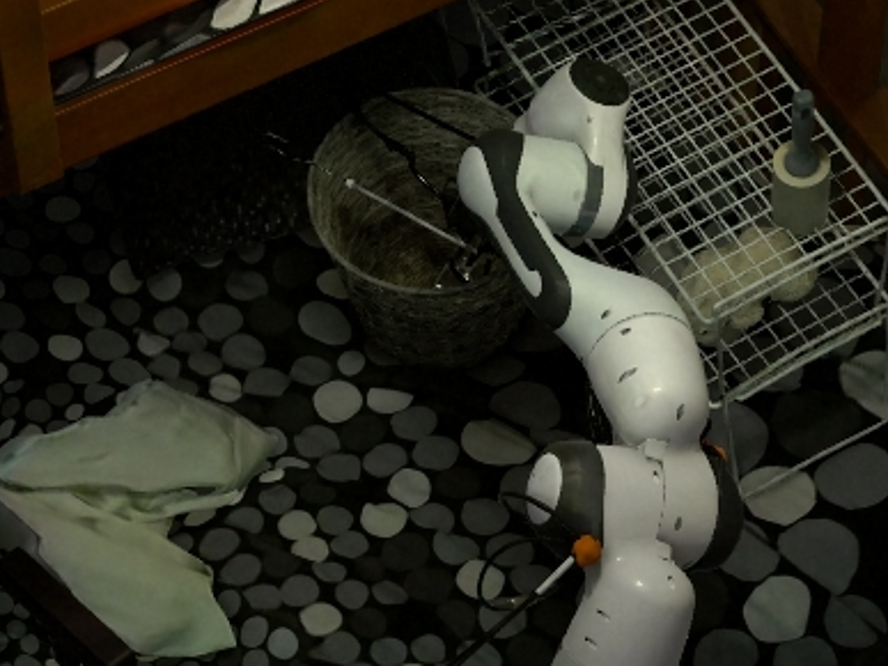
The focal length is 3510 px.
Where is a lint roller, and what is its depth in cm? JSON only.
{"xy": [795, 161], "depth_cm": 378.0}
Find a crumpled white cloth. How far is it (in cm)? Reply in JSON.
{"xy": [83, 522], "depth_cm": 396.8}
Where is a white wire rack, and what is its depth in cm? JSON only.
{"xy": [740, 391], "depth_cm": 397.4}
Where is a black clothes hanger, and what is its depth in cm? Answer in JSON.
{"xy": [349, 90], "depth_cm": 403.7}
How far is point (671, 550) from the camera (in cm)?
334.3
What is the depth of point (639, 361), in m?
3.347
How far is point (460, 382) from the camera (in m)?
4.166
